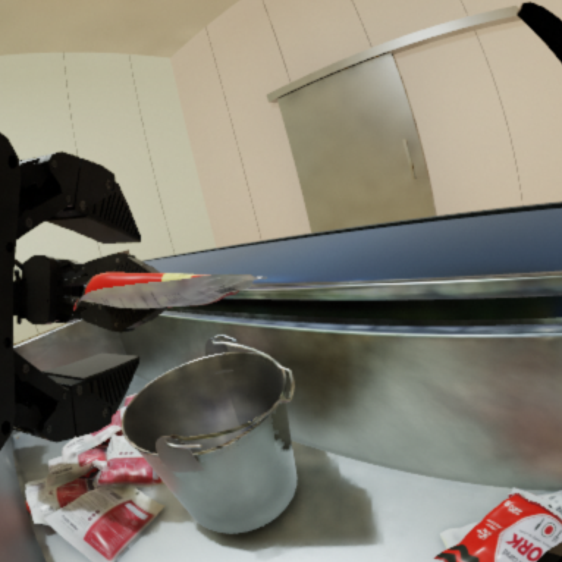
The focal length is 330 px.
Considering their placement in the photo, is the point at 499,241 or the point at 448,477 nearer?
the point at 448,477

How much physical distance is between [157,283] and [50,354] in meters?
0.76

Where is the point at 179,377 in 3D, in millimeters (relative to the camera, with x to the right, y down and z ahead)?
(-157, 154, 483)

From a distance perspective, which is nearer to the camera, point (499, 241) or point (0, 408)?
point (0, 408)

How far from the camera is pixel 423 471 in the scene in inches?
14.98

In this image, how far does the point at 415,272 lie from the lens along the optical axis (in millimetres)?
397

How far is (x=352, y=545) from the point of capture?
0.31 meters

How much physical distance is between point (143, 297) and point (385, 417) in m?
0.34

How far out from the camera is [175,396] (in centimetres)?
47.4

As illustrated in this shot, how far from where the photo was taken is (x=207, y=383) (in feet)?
1.65

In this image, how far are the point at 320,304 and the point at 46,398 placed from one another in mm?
398

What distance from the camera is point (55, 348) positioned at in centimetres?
73.8

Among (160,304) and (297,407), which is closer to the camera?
(160,304)

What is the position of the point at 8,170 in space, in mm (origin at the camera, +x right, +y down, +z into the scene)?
(-67, -27, 58)

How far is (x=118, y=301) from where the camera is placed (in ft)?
0.80

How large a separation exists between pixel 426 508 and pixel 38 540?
1.921ft

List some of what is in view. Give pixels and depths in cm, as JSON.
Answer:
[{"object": "packet", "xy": [134, 295], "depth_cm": 23.9}, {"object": "metal bucket", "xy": [188, 430], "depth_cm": 48.2}]

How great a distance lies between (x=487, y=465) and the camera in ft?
1.04
